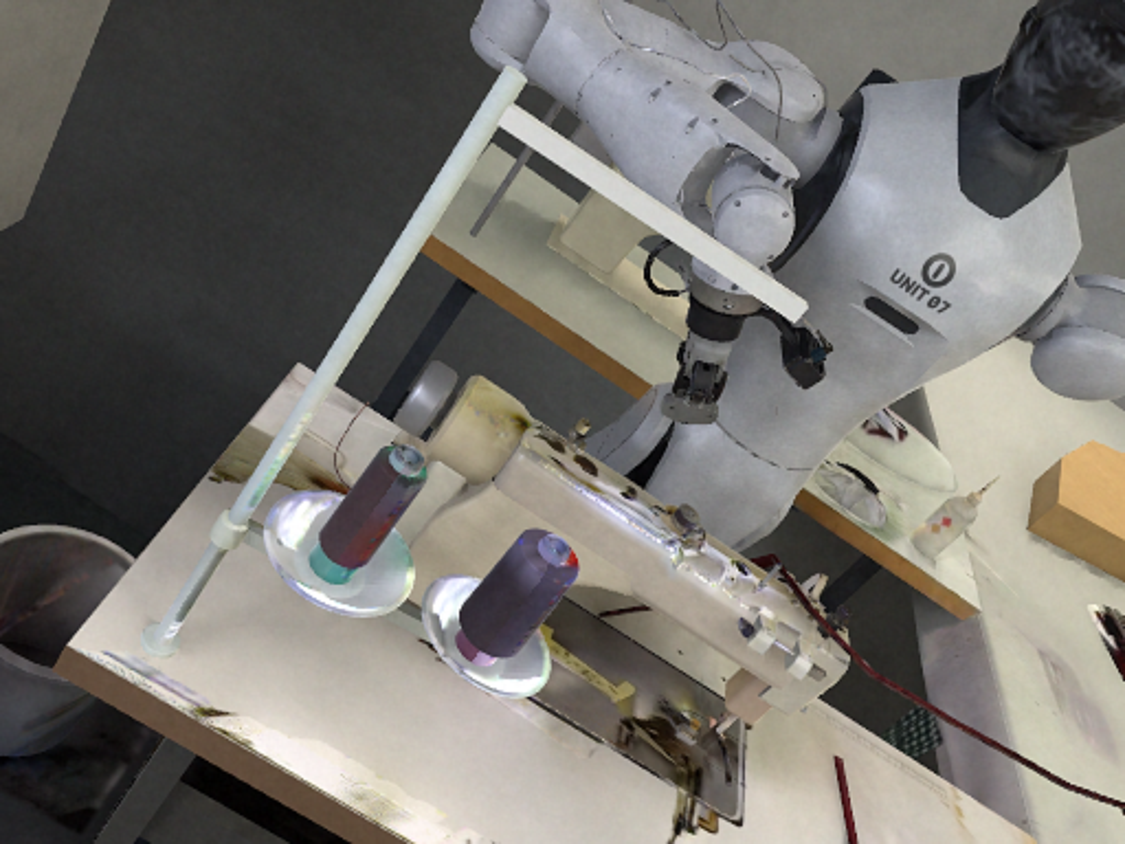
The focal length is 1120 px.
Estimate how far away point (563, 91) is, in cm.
108.9
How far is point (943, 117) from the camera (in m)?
1.21
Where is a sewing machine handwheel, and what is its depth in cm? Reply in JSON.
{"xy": [438, 396], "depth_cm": 111.5}
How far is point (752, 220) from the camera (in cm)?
100.4
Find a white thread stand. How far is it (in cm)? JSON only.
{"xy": [363, 590], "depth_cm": 90.5}
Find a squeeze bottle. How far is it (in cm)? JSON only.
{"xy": [930, 541], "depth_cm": 202.4}
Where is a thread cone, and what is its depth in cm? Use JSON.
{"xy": [510, 581], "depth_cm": 87.0}
